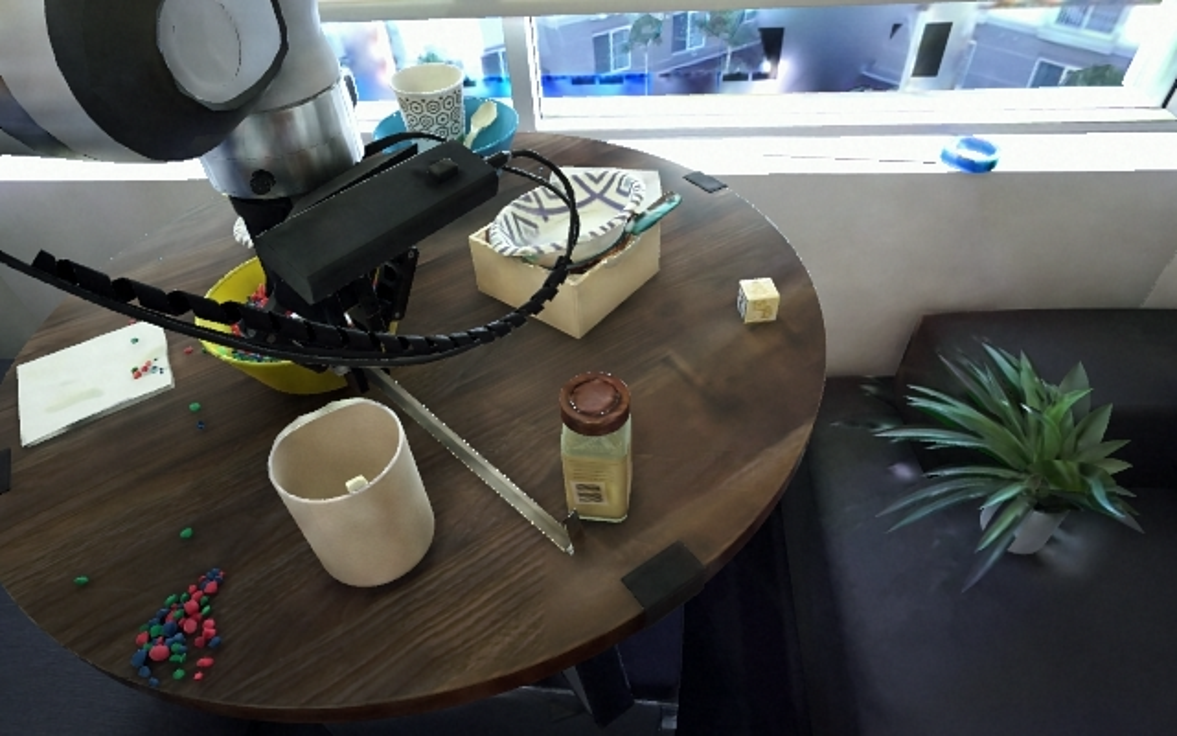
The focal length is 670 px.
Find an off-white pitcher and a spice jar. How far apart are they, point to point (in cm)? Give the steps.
Off-white pitcher: at (309, 471), depth ≈ 43.7 cm
Spice jar: at (594, 475), depth ≈ 43.4 cm
Gap in the image plane ≈ 18.7 cm
Depth gap = 43.7 - 43.4 = 0.3 cm
Straight-line distance = √(gap in the image plane² + depth gap²) = √(18.7² + 0.3²) = 18.7 cm
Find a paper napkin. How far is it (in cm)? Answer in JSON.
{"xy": [59, 383], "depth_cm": 59.7}
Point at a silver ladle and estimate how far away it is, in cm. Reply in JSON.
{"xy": [506, 490], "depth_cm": 47.1}
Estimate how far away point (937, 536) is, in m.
1.192
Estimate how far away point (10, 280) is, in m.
1.572
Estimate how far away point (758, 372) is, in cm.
57.3
